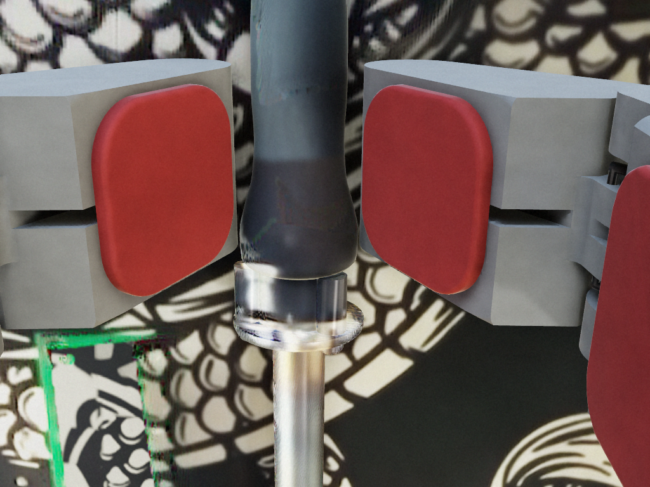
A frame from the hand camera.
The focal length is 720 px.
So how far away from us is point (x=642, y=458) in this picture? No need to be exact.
roughly 7cm

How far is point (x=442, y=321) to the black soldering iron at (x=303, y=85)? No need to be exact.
roughly 7cm

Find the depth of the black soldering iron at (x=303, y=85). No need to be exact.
roughly 12cm

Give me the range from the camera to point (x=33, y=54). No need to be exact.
roughly 14cm

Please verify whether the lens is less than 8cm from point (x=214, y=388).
no

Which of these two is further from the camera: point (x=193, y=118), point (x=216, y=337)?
point (x=216, y=337)

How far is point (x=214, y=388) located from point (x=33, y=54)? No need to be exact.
roughly 8cm

